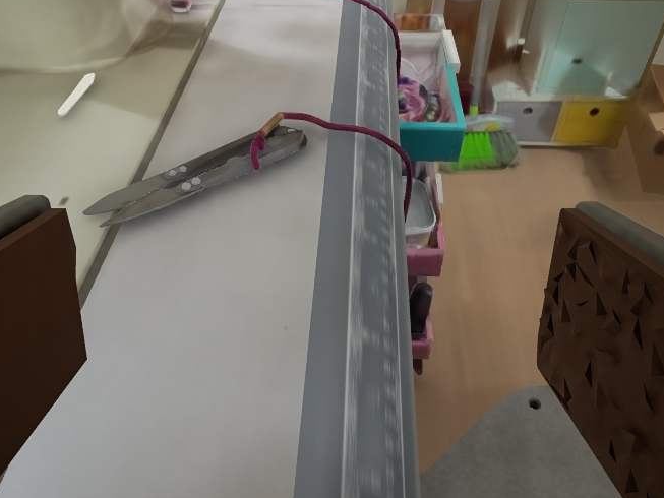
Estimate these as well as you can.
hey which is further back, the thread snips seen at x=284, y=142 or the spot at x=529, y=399 the spot at x=529, y=399
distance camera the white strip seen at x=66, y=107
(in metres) 0.290 m
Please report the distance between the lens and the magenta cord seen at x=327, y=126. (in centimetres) 27.7 cm
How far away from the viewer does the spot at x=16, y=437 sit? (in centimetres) 6.8 cm
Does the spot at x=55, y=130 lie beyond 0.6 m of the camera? no
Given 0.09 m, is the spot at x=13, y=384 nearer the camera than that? yes
